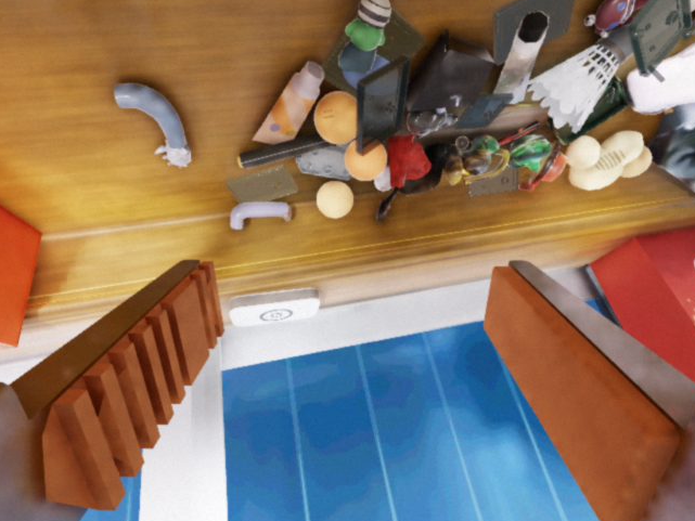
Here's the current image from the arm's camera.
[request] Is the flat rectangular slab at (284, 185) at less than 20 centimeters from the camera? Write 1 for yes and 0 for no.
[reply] 0
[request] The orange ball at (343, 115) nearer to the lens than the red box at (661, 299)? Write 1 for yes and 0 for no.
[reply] 1
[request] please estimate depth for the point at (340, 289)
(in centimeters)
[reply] 39.5 centimeters
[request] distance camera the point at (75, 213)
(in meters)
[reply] 0.332 meters
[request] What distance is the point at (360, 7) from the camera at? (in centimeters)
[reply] 20.6 centimeters
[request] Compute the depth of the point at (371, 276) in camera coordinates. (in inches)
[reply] 14.9 inches
